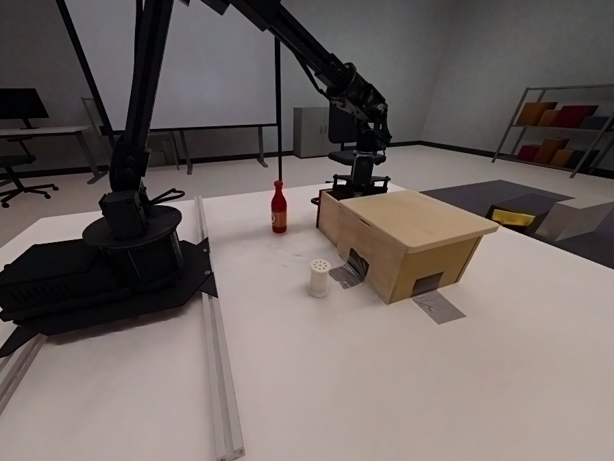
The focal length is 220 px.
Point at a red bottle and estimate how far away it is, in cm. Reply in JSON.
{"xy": [278, 221], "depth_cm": 45.9}
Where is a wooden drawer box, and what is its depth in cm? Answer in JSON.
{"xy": [403, 241], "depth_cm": 25.0}
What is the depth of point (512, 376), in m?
0.223
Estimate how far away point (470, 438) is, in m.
0.183
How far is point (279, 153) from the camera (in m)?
2.007
